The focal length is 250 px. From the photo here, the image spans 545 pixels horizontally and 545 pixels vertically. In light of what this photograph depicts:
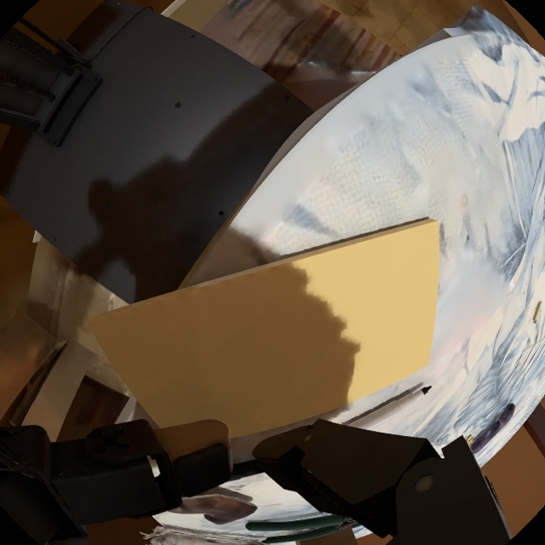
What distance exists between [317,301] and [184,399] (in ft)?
0.229

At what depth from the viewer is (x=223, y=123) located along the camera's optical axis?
381 mm

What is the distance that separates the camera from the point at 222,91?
359 mm

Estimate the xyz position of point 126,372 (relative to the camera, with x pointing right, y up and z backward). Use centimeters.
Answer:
(-6.0, -4.1, -8.3)

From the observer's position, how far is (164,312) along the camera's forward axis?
78 mm

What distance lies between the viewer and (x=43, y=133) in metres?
0.290

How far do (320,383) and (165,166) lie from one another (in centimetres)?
43.1

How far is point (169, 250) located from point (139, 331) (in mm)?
394

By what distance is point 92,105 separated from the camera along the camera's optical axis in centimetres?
31.3

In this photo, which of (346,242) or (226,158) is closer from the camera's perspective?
(346,242)

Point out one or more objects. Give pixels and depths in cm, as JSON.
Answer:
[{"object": "green pliers", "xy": [340, 522], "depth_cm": 18.1}, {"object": "yellow board", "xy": [220, 348], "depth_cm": 8.6}, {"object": "marker", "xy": [410, 399], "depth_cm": 11.9}]

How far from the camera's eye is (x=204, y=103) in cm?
36.2

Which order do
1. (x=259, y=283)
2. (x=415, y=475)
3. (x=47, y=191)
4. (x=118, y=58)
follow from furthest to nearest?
(x=47, y=191) → (x=118, y=58) → (x=259, y=283) → (x=415, y=475)

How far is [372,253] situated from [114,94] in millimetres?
531

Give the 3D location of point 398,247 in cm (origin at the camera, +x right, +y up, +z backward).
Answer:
(4.8, 1.0, -8.5)

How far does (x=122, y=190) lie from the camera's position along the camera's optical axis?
38.5 cm

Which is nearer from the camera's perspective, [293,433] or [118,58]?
[293,433]

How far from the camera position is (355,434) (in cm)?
5.5
